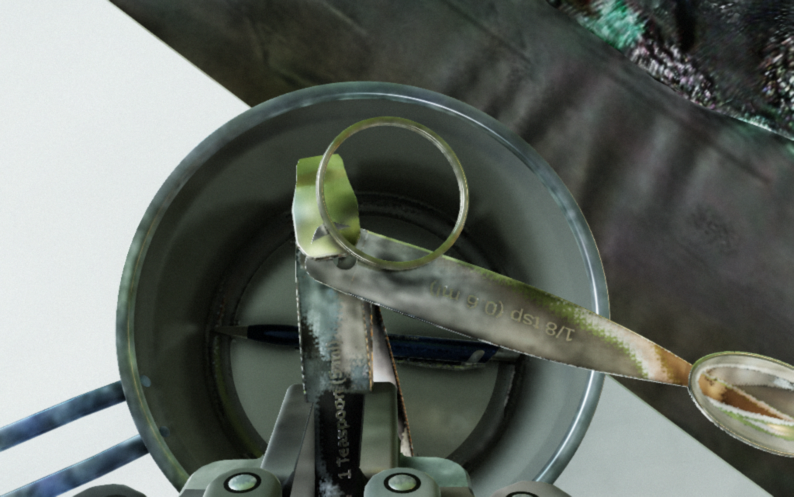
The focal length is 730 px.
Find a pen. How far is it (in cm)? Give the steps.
Location: (453, 350)
Edge pixels: (451, 369), (454, 339)
Apparent size = √((454 - 451)² + (369 - 339)²) = 30 px
Actual size ≈ 1.4 cm
Depth = focal length × actual size / apparent size = 730 × 1.4 / 30 = 34.1 cm
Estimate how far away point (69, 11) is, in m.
0.40
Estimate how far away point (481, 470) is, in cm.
31.8
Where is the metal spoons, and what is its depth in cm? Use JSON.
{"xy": [723, 384], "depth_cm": 15.9}
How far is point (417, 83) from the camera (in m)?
0.63
